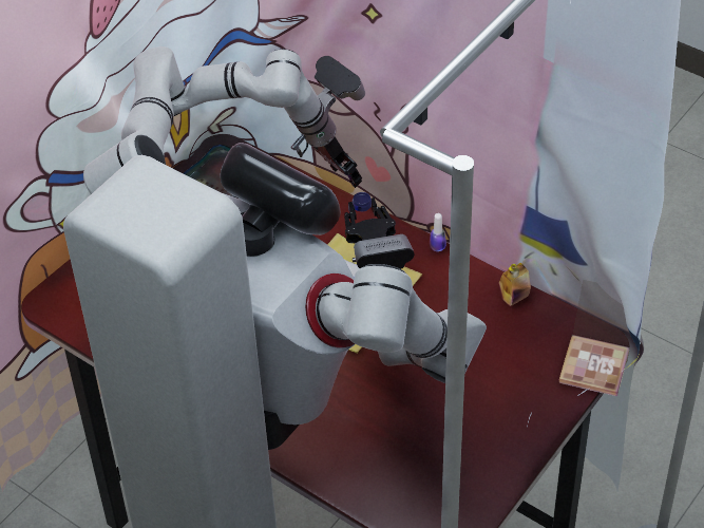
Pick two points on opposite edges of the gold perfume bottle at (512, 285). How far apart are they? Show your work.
Actual size ≈ 6.3 cm
Endpoints: (500, 293), (528, 276)
Apparent size = √((528 − 500)² + (293 − 276)²) = 33 px
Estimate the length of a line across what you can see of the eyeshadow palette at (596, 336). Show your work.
Actual size ≈ 10.1 cm
Endpoints: (573, 331), (630, 345)
Apparent size = √((630 − 573)² + (345 − 331)²) = 59 px
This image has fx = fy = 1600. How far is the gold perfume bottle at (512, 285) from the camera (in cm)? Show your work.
Depth = focal length × actual size ÷ apparent size = 1600 × 6.3 ÷ 33 = 305.5 cm
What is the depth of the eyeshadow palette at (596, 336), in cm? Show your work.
Depth = focal length × actual size ÷ apparent size = 1600 × 10.1 ÷ 59 = 273.9 cm
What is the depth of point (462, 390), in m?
1.89
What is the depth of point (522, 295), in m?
2.91
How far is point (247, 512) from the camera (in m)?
2.50
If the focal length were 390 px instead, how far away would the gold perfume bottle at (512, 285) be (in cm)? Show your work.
Depth = focal length × actual size ÷ apparent size = 390 × 6.3 ÷ 33 = 74.5 cm
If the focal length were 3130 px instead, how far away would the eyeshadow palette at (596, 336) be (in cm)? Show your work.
Depth = focal length × actual size ÷ apparent size = 3130 × 10.1 ÷ 59 = 535.8 cm
